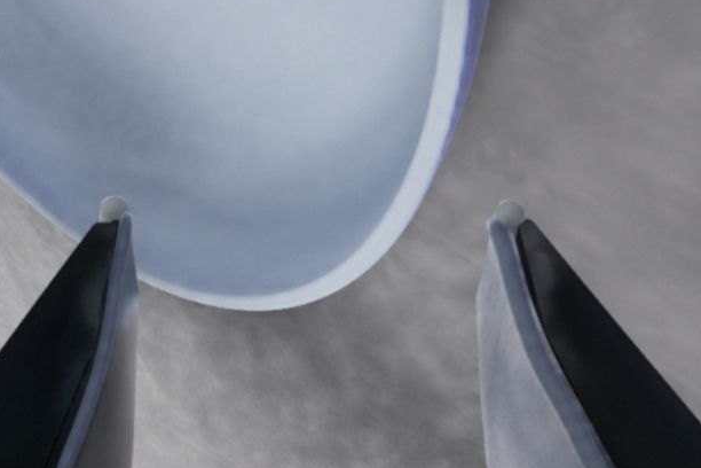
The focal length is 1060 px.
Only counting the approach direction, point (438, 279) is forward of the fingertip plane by 6 cm.
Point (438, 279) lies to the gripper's right.
